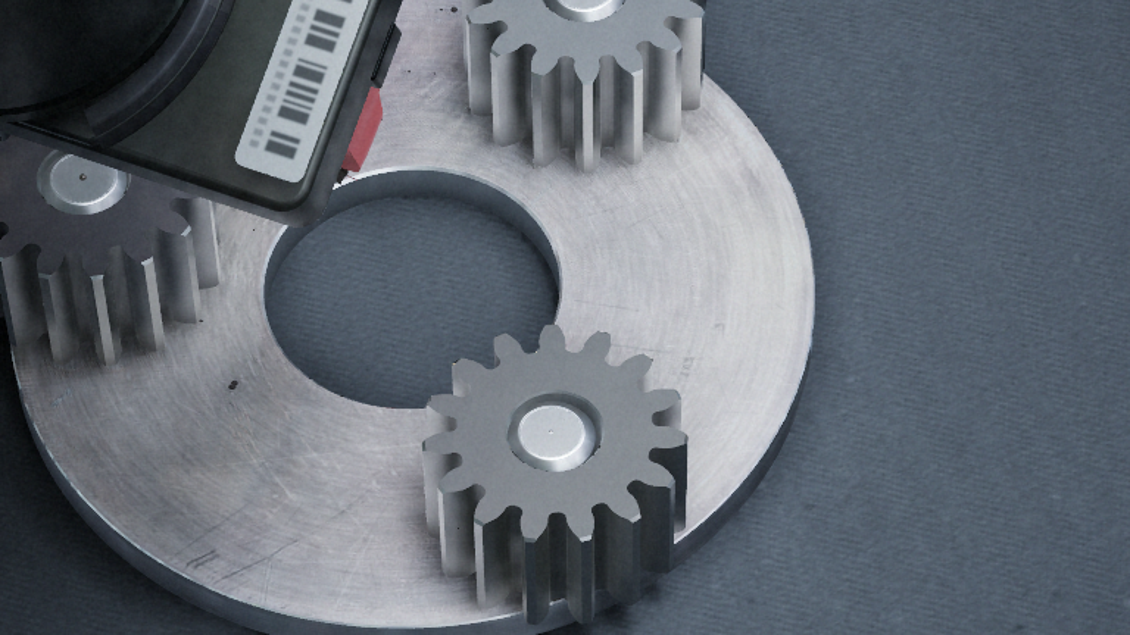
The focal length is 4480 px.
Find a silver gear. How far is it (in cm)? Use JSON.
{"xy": [576, 84], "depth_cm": 76.1}
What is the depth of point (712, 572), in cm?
73.9
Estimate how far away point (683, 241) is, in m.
0.769
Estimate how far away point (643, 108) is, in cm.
77.7
